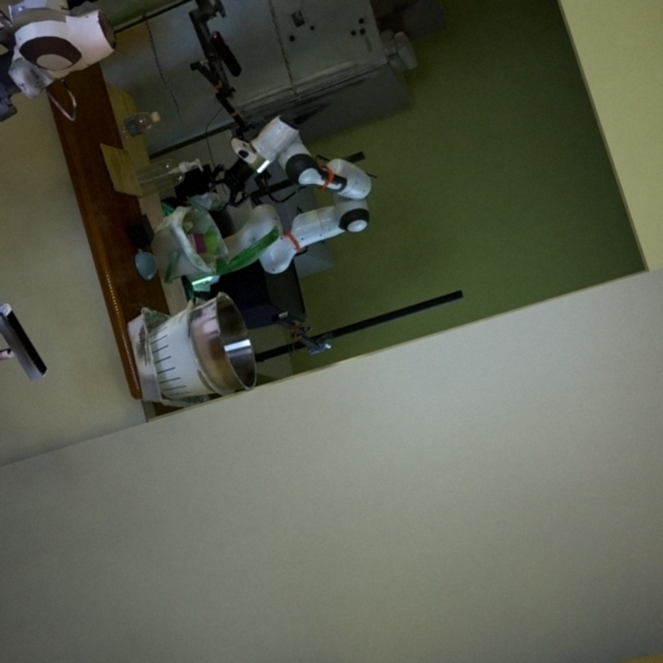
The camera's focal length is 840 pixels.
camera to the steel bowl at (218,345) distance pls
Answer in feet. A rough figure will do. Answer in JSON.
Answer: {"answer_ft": 6}
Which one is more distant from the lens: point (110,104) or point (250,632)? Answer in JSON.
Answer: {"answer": "point (110,104)"}
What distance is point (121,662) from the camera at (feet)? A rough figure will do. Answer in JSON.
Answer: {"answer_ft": 7}
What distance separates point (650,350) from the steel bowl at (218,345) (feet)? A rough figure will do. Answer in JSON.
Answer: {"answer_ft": 3}
